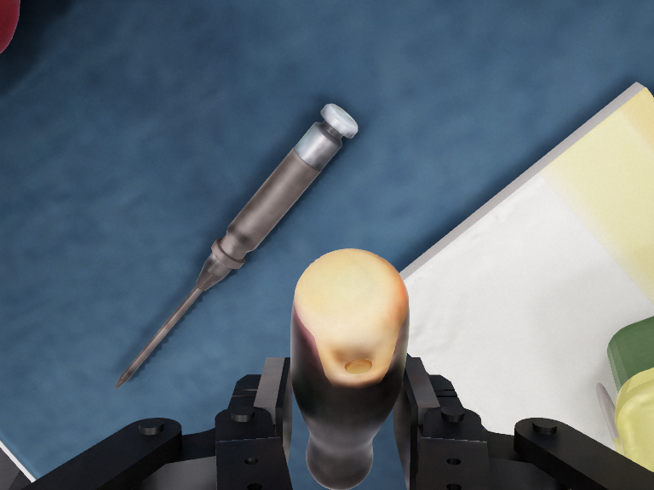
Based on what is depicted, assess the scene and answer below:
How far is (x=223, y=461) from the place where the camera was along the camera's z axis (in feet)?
0.428

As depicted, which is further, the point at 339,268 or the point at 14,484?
the point at 14,484

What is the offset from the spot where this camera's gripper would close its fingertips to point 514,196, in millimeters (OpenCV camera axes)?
(73, -61, 110)

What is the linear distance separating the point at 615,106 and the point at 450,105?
64mm

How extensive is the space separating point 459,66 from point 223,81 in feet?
0.312

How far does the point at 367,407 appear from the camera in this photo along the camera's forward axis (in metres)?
0.176

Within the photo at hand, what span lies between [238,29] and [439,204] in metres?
0.111

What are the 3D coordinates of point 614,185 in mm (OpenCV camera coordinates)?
(117, -24, 307)

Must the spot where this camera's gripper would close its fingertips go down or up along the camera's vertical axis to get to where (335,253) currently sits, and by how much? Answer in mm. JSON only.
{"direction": "up", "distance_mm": 40}

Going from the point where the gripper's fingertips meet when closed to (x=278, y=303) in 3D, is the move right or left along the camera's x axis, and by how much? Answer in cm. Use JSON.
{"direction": "left", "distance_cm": 2.7}

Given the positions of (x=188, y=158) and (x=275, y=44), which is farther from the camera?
(x=188, y=158)

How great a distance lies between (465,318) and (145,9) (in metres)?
0.186

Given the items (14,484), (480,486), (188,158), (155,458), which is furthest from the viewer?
(14,484)

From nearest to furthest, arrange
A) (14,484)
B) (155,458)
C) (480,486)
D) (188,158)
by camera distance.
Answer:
(480,486), (155,458), (188,158), (14,484)

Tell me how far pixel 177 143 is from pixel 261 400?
0.173 meters

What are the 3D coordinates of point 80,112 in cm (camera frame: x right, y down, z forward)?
(-10.3, -5.5, 31.5)

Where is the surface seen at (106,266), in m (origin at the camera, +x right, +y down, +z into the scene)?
(-0.101, 0.010, 0.344)

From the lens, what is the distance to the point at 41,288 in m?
0.350

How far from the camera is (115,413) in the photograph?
377 mm

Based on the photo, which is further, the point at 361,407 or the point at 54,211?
the point at 54,211

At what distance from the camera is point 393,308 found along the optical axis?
0.157m

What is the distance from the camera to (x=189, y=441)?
0.160m

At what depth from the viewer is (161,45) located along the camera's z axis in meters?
0.302

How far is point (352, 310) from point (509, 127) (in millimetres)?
181

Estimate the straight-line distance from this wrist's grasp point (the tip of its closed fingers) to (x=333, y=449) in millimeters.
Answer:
15

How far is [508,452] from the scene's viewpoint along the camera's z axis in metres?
0.156

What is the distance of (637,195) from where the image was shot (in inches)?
12.12
